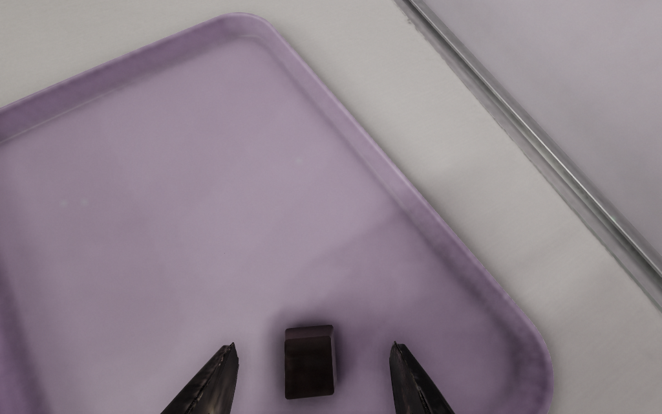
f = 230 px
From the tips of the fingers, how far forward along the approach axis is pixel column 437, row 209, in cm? 7.2cm
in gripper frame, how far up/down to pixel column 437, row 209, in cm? Up: 3.2cm
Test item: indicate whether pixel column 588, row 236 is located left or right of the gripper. Right
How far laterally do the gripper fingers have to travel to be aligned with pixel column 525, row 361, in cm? Right: 10.7cm
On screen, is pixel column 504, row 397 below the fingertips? Yes
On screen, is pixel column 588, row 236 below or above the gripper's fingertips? Above
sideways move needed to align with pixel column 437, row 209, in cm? Right: 7.5cm
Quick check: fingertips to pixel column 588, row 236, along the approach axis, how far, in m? 0.064m
